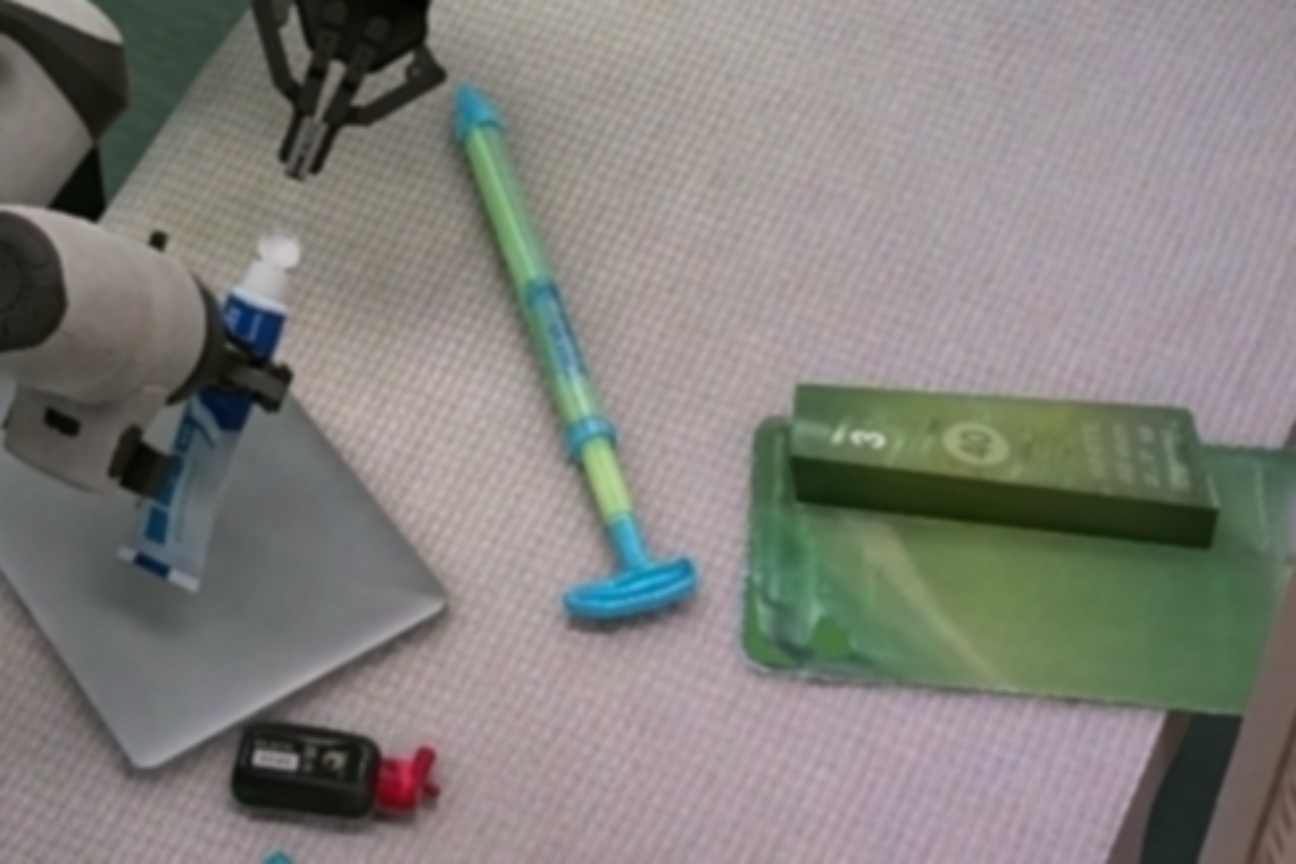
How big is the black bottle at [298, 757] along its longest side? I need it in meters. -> 0.08 m, roughly.
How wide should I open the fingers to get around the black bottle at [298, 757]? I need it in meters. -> About 0.05 m.
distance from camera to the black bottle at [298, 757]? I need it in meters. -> About 1.90 m.
